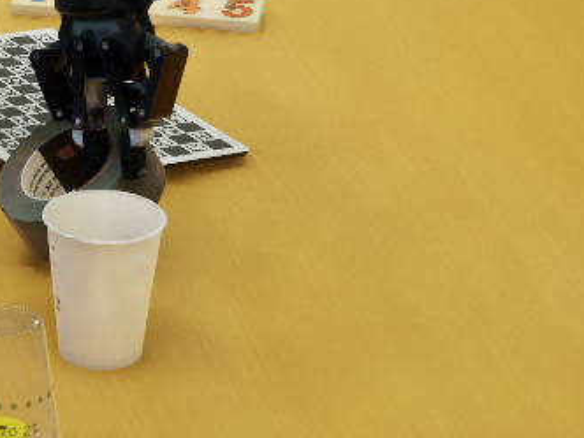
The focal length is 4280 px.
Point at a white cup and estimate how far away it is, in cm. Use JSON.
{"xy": [109, 277], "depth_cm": 305.2}
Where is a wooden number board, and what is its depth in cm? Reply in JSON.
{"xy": [245, 18], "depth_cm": 369.0}
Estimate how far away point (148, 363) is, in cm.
310.1
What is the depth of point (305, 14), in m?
3.731
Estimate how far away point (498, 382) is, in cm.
308.3
